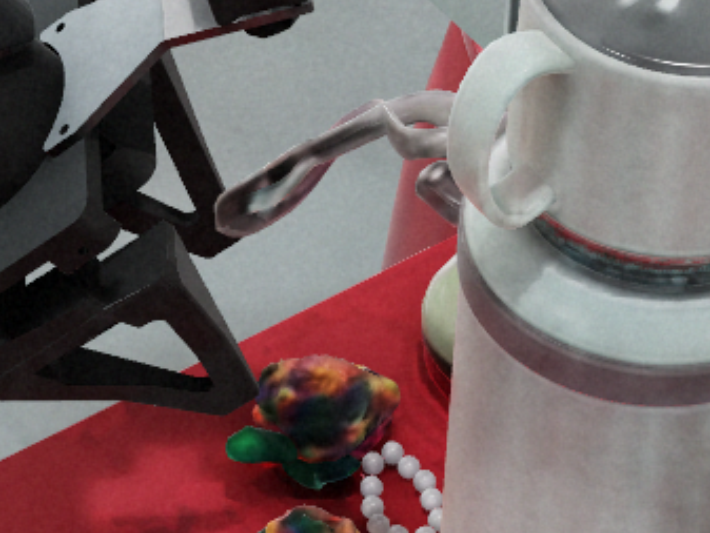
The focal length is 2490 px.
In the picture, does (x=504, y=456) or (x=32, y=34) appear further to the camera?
(x=32, y=34)

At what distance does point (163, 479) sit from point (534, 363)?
0.239 metres

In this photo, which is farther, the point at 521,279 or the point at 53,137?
the point at 53,137

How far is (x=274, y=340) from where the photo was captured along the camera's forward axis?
0.799 m

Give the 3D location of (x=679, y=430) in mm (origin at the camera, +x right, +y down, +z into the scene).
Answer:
(71, 36, 549)

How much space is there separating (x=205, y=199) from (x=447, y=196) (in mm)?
173

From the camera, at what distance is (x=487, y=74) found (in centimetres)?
49.3

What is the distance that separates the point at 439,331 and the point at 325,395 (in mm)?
43

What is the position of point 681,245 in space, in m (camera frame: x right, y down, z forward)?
(0.067, -0.004, 0.518)

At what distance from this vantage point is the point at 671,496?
0.566 m

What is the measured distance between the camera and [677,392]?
538mm

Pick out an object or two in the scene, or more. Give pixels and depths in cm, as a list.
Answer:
- white thermos bottle (624, 437): 55.1 cm
- multicoloured yarn flower (312, 399): 74.9 cm

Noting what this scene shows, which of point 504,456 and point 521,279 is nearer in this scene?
point 521,279

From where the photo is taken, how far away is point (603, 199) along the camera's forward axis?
1.686 ft

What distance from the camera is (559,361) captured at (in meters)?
0.540

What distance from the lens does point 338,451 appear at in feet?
2.457

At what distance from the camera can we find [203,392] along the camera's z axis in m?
0.696
